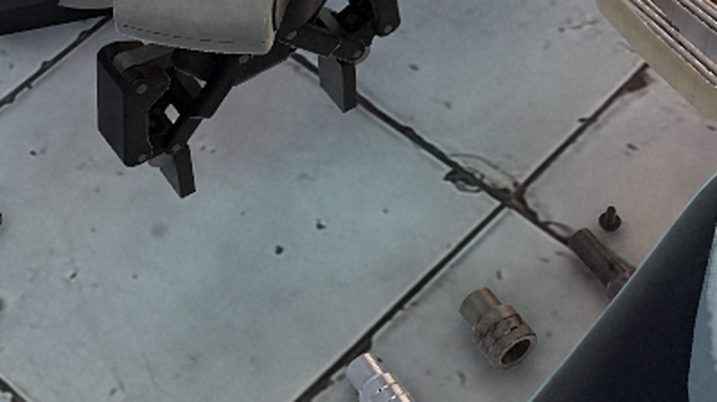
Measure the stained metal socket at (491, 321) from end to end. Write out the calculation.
Real size ≈ 4.9 cm
Endpoints: (469, 295), (523, 360)
Size in the image = √((523 − 469)² + (360 − 295)²) = 85 px
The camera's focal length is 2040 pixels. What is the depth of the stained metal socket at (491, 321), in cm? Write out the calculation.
Depth = focal length × real size ÷ size in the image = 2040 × 4.9 ÷ 85 = 117.6 cm
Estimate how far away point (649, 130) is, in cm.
130.4
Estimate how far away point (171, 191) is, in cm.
130.3
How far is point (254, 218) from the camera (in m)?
1.284
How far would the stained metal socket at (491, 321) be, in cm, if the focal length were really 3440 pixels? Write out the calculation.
Depth = focal length × real size ÷ size in the image = 3440 × 4.9 ÷ 85 = 198.3 cm
